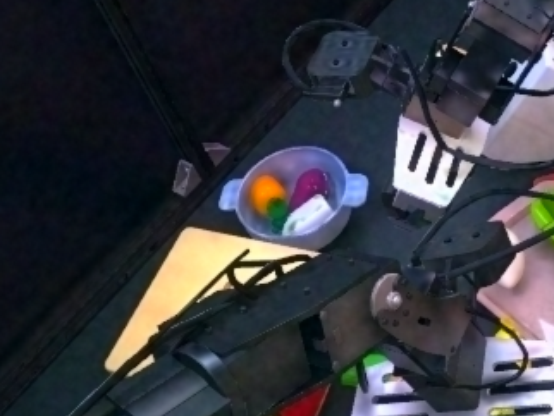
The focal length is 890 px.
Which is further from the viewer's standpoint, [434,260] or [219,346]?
[434,260]

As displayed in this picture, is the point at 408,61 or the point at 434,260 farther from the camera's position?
the point at 408,61

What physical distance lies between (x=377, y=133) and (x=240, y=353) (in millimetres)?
625

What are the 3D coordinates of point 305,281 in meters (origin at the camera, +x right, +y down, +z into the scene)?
(0.014, 0.036, 0.441)

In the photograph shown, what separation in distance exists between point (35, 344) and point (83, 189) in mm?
165

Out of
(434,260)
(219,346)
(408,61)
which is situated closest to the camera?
(219,346)

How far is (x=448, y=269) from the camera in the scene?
1.779 ft

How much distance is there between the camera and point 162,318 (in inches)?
30.53

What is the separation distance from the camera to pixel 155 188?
0.98 metres

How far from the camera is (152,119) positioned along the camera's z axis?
36.74 inches

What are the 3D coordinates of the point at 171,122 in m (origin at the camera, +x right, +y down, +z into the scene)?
(-0.110, -0.089, 0.922)

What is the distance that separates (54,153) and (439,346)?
0.51 meters

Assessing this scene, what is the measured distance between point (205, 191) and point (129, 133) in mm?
128

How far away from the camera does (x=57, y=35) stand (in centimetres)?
80.9

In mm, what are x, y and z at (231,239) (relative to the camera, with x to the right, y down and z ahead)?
(-41, 28, 807)

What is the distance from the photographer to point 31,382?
917 mm

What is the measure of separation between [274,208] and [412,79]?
12.27 inches

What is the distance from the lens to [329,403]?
2.636ft

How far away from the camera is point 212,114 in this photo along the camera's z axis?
997 mm

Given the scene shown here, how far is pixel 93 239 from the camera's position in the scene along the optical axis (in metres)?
0.94

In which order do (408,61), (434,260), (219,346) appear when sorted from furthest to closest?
(408,61) > (434,260) > (219,346)

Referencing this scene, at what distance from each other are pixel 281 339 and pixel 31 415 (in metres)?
0.56
